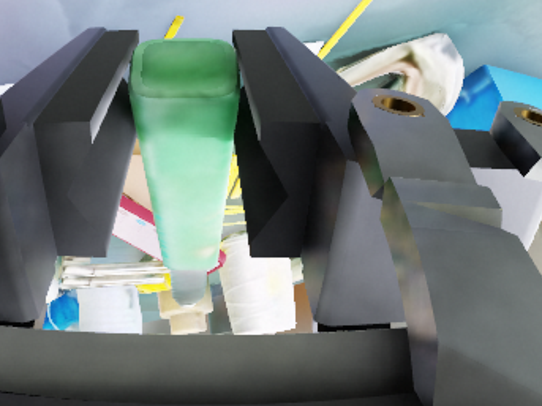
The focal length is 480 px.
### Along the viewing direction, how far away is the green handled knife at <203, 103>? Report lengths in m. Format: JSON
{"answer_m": 0.087}

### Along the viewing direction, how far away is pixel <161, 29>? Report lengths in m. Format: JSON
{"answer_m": 0.272}

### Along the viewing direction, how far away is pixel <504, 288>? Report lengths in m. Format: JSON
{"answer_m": 0.026}

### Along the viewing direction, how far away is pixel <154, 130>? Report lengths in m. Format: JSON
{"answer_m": 0.093}

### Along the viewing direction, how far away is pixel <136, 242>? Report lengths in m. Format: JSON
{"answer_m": 0.417}

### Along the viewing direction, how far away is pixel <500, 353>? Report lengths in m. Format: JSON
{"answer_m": 0.022}

